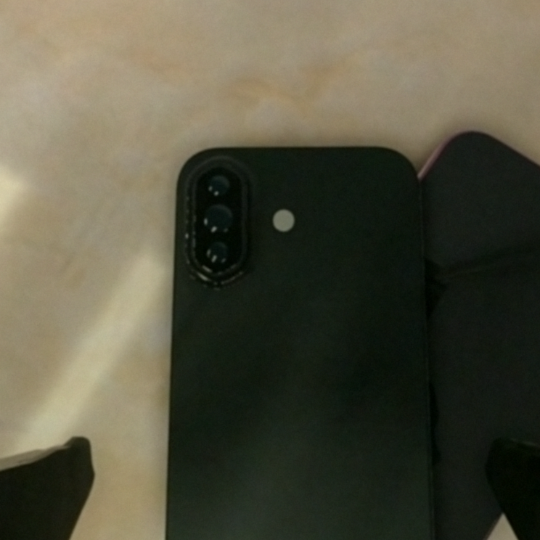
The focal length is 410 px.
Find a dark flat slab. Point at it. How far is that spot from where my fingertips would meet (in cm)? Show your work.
Where the fingertips would meet: pixel (292, 429), depth ≈ 9.1 cm
Dark flat slab: pixel (308, 523), depth ≈ 10.7 cm
Ahead = object depth − fingertip depth = 10.7 − 9.1 = 1.6 cm
Right of the fingertips ≈ 0.5 cm
Down from the fingertips ≈ 3.2 cm
Distance = √(ahead² + right² + down²) = √(1.6² + 0.5² + 3.2²) = 3.6 cm
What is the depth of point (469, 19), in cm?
13.9
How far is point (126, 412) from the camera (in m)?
0.126
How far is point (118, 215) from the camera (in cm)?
13.0
